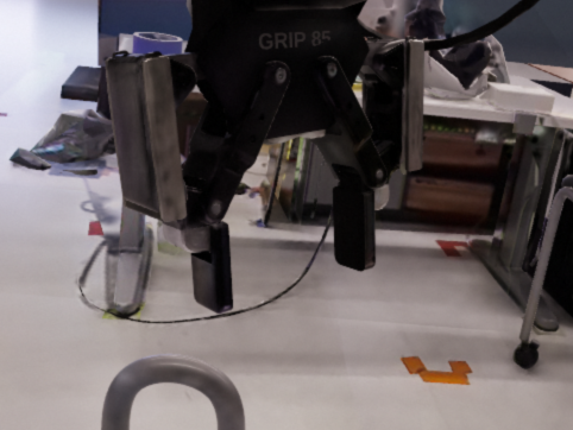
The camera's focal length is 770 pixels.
Input: Are the camera and the tap spout seen at (x=114, y=419) less than 20 cm apart?
Output: Nope.
Input: Please compute the straight-line distance between the tap spout seen at (x=114, y=419) and the point at (x=382, y=50).
Output: 32.8 cm.
Input: What distance separates the point at (x=118, y=429) from the camera?
Output: 53.6 cm.
Input: What's the range from the camera to the point at (x=307, y=89)?
Output: 31.4 cm.
Input: what is distance of the point at (x=331, y=59) to the camera
Output: 31.0 cm.
Input: Estimate the distance from the camera to the point at (x=522, y=362).
Output: 174.6 cm.
